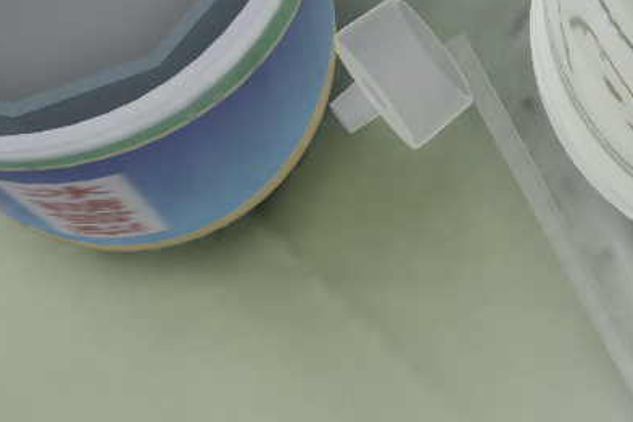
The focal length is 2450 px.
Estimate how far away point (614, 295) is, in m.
0.360
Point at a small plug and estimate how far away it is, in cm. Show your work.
Pixel: (400, 91)
Opposite edges: (346, 27), (433, 135)
Size in pixels = sqrt((433 - 346)^2 + (135 - 27)^2) = 139 px
Real size ≈ 2.0 cm
Depth = focal length * real size / size in pixels = 2450 * 2.0 / 139 = 35.3 cm
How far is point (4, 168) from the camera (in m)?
0.264
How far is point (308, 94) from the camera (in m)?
0.327
